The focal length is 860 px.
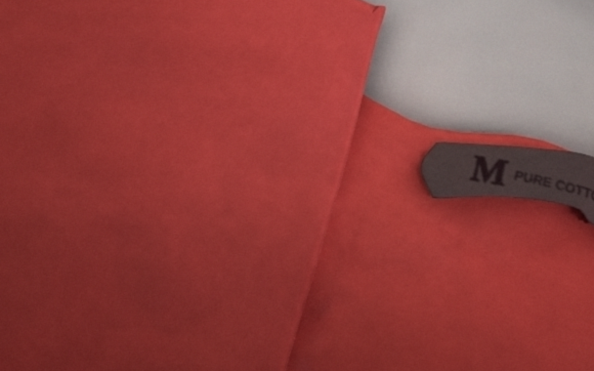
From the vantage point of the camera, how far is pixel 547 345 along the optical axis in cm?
21.0

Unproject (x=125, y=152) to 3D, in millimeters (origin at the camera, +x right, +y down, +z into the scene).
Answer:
(-43, -8, 217)

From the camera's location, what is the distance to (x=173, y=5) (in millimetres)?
229

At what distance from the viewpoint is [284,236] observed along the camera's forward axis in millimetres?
214

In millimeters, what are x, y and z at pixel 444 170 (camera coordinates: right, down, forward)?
(37, -4, 220)

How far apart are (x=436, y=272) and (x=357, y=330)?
0.025m

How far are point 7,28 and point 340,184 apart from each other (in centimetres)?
9.7

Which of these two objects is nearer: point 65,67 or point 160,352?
point 160,352

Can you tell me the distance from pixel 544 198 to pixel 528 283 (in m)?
0.022

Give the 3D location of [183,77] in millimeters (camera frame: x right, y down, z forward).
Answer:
(-29, -28, 224)

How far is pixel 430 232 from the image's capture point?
0.218 meters

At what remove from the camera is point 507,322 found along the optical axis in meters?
0.211

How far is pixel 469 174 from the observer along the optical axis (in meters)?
0.218

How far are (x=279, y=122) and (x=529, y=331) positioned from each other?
0.266 ft

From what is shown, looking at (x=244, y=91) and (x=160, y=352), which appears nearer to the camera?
(x=160, y=352)

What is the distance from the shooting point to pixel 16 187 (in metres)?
0.213

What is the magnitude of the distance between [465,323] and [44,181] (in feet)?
0.360

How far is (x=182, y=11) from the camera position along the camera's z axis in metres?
0.229

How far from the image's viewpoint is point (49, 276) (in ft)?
0.675
